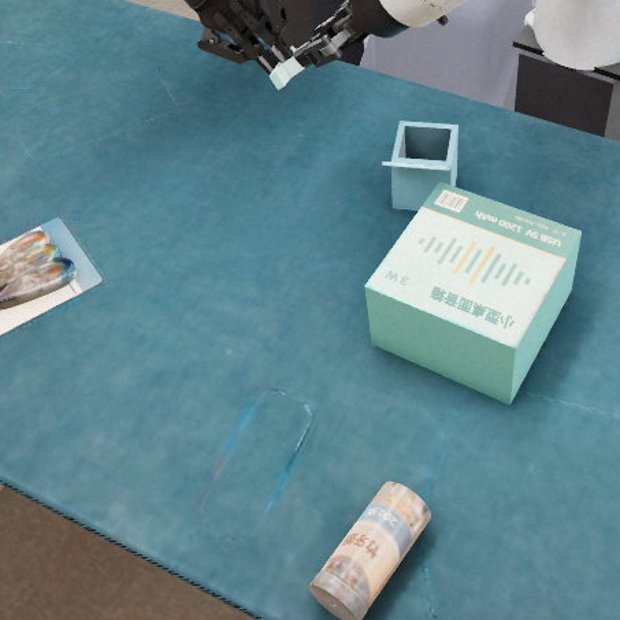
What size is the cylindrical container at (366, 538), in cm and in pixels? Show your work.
Real size ≈ 9.9 cm
Edges: (347, 585), (414, 494)
Apparent size = sqrt((414 - 347)^2 + (585 - 494)^2) = 113 px
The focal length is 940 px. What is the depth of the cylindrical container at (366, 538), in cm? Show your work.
Depth = focal length * real size / apparent size = 940 * 9.9 / 113 = 82.4 cm
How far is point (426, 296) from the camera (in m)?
0.913
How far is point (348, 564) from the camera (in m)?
0.795
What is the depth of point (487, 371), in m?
0.920
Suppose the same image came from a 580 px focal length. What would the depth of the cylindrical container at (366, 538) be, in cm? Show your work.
Depth = focal length * real size / apparent size = 580 * 9.9 / 113 = 50.8 cm
